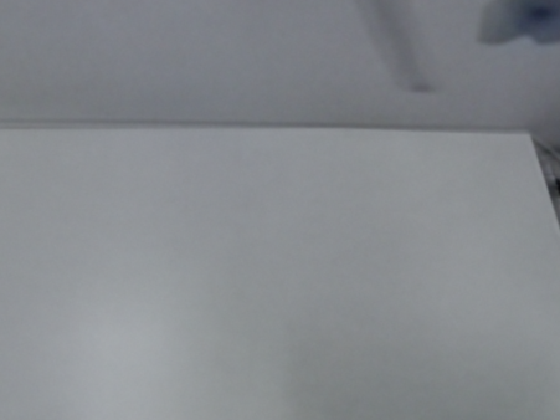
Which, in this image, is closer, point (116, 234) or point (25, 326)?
point (25, 326)

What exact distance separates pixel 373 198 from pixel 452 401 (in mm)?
99

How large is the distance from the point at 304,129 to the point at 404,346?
12.0 centimetres

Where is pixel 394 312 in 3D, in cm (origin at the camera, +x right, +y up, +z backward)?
(5.1, -4.6, -27.0)

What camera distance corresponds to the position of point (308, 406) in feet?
0.809

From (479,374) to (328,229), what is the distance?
0.091 meters

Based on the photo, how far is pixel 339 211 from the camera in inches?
11.45

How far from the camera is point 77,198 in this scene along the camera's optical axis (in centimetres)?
27.8

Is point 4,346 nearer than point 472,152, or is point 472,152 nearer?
point 4,346

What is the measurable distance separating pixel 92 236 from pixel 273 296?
3.57 inches

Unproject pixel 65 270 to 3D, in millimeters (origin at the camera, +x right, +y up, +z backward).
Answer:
(-100, -28, -261)

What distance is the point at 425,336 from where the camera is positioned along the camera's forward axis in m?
0.267

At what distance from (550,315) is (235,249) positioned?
146 mm

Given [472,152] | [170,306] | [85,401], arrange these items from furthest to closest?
[472,152], [170,306], [85,401]

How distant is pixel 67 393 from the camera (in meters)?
0.237

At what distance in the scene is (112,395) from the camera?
23.9 cm

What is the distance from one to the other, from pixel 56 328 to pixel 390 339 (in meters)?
0.148

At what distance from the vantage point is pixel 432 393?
0.838ft

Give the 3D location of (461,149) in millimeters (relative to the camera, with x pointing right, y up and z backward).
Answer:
(94, 32, -316)

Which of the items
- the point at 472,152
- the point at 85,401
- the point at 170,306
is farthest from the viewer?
the point at 472,152

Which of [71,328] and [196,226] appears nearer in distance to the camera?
[71,328]

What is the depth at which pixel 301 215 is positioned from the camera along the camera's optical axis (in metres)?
0.287

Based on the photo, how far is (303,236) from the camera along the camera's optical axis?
11.12 inches
